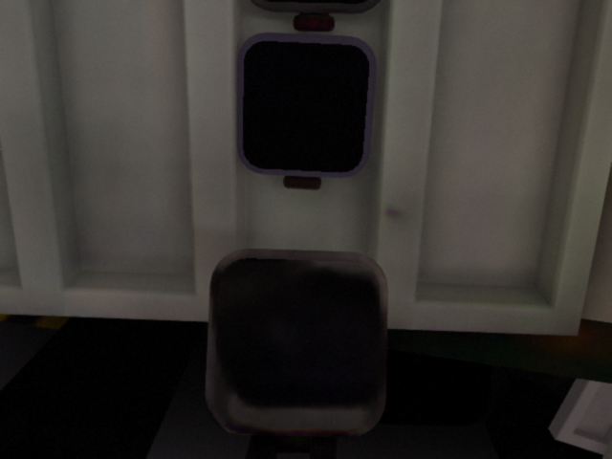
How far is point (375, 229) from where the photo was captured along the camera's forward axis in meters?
0.210

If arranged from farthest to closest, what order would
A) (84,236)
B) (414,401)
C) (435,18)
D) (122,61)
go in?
(414,401) > (84,236) > (122,61) > (435,18)

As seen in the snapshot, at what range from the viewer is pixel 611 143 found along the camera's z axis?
19.6cm

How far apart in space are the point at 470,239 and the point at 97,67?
0.510 ft

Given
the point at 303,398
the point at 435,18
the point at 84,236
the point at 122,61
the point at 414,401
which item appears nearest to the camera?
the point at 303,398

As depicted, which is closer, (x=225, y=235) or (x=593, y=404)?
(x=225, y=235)

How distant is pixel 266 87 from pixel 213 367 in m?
0.096

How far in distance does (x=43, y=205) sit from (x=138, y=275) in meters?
0.045

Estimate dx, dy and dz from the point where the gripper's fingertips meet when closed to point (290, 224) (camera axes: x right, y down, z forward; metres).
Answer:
(-0.003, -0.067, 0.069)

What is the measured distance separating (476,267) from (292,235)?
75mm

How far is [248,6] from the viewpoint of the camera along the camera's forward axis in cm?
20.1

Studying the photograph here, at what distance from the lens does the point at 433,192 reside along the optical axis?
22.0 cm

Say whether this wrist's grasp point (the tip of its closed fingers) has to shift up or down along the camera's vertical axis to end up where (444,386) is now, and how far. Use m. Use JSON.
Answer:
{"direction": "down", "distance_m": 0.126}

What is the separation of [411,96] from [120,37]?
0.347 feet

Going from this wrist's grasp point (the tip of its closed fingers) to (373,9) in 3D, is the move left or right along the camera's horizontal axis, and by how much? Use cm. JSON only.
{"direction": "right", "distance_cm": 2.7}

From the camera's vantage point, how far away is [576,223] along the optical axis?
8.07 inches

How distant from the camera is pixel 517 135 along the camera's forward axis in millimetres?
212

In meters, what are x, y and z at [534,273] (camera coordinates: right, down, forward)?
(0.091, 0.017, 0.229)

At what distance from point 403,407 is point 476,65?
579 mm

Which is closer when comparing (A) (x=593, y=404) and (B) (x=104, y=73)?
(B) (x=104, y=73)

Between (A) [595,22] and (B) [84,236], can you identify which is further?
(B) [84,236]

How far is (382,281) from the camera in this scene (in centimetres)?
15.1

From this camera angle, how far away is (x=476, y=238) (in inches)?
8.87

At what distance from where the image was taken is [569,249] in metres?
0.208

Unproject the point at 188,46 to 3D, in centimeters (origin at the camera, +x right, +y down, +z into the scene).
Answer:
(-3.9, -6.1, 19.0)

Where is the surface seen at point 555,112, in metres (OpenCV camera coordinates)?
(0.091, -0.043, 0.209)

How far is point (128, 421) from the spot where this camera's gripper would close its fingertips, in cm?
41.0
